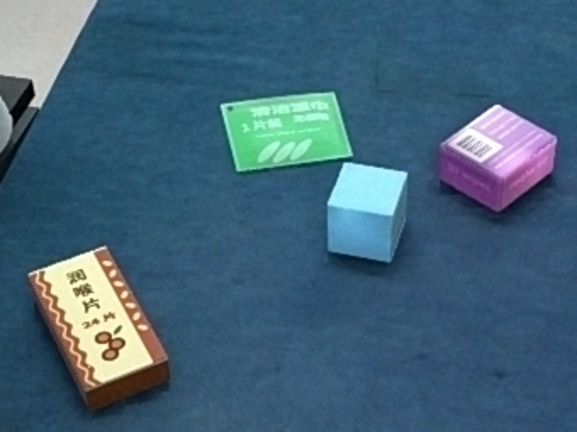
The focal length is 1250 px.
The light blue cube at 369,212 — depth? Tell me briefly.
0.894 m from the camera.
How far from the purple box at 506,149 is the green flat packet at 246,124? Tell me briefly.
I get 0.221 m.
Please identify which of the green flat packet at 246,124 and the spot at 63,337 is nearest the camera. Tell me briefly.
The spot at 63,337.
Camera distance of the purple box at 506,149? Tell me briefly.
The purple box at 506,149 sits about 0.958 m away.
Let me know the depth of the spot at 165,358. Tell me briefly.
The depth is 0.831 m.
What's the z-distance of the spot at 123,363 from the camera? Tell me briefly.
It's 0.828 m away.
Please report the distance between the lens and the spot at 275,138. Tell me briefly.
Estimated at 1.026 m.
